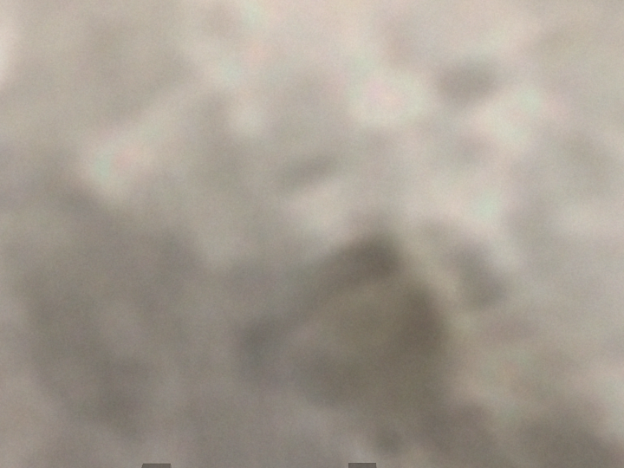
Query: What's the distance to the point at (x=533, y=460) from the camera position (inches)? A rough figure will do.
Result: 9 inches
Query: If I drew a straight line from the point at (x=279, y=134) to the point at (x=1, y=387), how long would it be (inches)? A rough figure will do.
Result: 3 inches
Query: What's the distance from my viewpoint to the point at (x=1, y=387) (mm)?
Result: 246 millimeters
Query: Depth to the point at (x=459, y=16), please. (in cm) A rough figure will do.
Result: 21 centimeters
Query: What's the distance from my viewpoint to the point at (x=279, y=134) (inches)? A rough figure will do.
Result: 9 inches
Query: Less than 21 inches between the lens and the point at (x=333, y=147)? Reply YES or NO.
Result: YES
